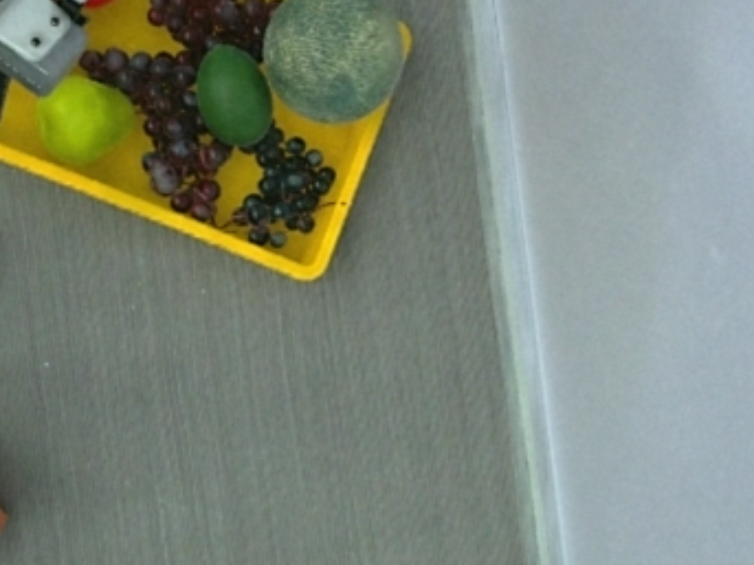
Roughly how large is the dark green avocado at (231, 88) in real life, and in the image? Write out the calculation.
True size ≈ 9.1 cm
Endpoints: (216, 44), (250, 145)
Size in the image = √((250 - 216)² + (145 - 44)²) = 107 px
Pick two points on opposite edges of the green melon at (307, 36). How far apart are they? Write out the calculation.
True size ≈ 11.3 cm
Endpoints: (263, 52), (388, 7)
Size in the image = √((388 - 263)² + (52 - 7)²) = 133 px
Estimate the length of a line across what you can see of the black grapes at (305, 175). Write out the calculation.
True size ≈ 7.2 cm
Endpoints: (257, 187), (334, 169)
Size in the image = √((334 - 257)² + (187 - 169)²) = 79 px
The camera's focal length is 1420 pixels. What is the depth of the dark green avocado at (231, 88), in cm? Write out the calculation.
Distance = focal length · true size / size in the image = 1420 · 9.1 / 107 = 120.8 cm
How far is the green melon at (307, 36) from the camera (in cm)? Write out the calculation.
Distance = focal length · true size / size in the image = 1420 · 11.3 / 133 = 120.6 cm
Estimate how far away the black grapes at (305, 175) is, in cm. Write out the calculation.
Distance = focal length · true size / size in the image = 1420 · 7.2 / 79 = 129.4 cm
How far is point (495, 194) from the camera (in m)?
1.348
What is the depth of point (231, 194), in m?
1.292
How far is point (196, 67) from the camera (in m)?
1.249
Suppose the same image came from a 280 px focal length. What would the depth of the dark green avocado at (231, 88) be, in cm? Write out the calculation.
Distance = focal length · true size / size in the image = 280 · 9.1 / 107 = 23.8 cm
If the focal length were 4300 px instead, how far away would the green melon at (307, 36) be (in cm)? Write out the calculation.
Distance = focal length · true size / size in the image = 4300 · 11.3 / 133 = 365.3 cm
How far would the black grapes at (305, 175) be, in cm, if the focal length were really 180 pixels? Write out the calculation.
Distance = focal length · true size / size in the image = 180 · 7.2 / 79 = 16.4 cm
